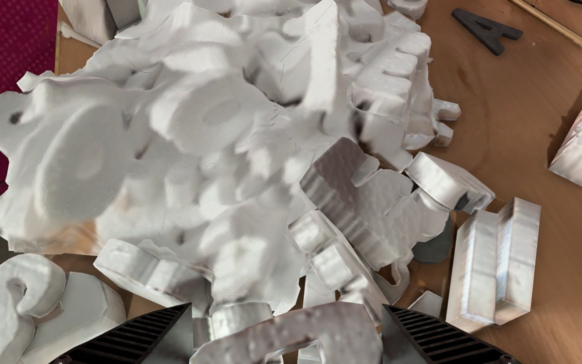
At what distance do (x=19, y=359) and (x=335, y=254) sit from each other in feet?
0.509

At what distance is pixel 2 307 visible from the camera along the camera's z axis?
0.606 feet

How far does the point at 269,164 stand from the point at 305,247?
0.147 ft

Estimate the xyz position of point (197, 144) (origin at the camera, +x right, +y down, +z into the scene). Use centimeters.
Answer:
(-5.1, -2.0, 22.0)

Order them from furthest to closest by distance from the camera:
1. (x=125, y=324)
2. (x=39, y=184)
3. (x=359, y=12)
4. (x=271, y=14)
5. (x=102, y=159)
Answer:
(x=359, y=12), (x=271, y=14), (x=102, y=159), (x=39, y=184), (x=125, y=324)

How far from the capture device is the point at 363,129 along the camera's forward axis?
23.8cm

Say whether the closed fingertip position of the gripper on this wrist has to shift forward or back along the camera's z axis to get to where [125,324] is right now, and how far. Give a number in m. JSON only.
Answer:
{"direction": "back", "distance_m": 0.028}

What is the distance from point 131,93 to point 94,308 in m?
0.123

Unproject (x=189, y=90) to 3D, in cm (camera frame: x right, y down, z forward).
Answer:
(-5.5, -5.0, 22.1)

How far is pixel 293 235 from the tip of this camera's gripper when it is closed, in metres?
0.053

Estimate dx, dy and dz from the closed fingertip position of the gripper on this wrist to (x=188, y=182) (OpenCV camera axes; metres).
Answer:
(-0.054, -0.055, 0.065)

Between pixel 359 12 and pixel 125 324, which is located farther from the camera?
pixel 359 12

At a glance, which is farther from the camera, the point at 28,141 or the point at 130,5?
the point at 130,5

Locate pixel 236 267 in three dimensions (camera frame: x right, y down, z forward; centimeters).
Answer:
(-2.6, 4.0, 19.2)

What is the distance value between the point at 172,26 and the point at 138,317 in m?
0.193

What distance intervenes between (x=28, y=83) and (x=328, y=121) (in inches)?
7.02

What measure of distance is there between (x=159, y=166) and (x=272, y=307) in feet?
0.322

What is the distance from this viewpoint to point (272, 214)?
20.7 centimetres

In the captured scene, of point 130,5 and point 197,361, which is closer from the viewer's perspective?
point 197,361

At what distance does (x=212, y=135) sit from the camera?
226 mm

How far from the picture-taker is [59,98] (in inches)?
8.23

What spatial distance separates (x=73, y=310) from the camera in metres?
0.198

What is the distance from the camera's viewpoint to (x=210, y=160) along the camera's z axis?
227 millimetres

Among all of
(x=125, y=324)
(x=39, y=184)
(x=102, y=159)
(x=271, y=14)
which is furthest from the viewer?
(x=271, y=14)

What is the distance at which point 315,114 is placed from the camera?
0.232 m

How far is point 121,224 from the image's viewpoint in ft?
0.716

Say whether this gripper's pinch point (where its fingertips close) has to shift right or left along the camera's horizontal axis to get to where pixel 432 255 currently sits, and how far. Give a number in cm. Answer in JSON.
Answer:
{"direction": "right", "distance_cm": 8.5}
